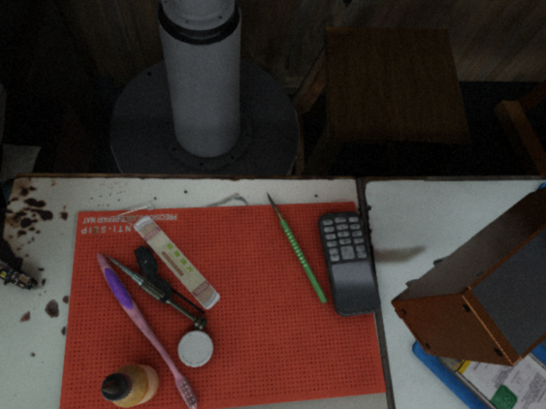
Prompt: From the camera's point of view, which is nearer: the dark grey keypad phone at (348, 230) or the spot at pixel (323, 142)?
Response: The dark grey keypad phone at (348, 230)

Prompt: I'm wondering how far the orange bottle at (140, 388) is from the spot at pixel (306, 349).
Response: Approximately 16 cm

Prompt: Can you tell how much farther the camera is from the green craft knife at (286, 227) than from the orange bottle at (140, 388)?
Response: Approximately 13 cm

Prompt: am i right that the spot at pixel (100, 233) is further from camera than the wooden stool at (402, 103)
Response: Nope

